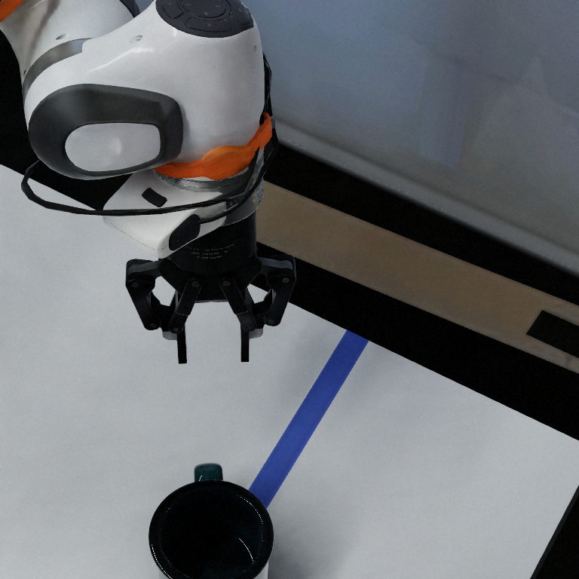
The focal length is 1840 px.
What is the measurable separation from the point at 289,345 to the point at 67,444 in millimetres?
229

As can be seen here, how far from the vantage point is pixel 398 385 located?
1.718 metres

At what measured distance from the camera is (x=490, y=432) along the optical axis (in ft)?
5.557

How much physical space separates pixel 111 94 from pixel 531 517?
592 mm

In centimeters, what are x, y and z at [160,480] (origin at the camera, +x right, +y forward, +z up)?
(-11.7, 166.2, -17.3)

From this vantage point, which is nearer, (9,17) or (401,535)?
(9,17)

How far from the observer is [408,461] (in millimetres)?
1677

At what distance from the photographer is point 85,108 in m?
1.309

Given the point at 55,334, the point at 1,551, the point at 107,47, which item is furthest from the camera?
the point at 55,334

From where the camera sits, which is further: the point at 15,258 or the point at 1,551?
the point at 15,258

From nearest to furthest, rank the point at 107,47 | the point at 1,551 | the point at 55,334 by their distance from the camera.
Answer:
the point at 107,47 → the point at 1,551 → the point at 55,334

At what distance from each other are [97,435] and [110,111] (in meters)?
0.459

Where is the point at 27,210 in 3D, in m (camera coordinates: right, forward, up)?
(-0.259, 1.814, 0.078)

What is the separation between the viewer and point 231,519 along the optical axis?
1.600 m

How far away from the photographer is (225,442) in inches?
66.28

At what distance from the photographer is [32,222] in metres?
1.807

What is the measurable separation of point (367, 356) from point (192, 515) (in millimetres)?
251

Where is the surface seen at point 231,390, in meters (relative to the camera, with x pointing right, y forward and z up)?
(-0.054, 1.712, -0.095)

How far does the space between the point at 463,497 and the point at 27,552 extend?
393 mm

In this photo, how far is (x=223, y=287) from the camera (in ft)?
4.891

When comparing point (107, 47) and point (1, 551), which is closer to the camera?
point (107, 47)

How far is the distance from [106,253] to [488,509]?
1.469 feet

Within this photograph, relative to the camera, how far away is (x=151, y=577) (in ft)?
5.292
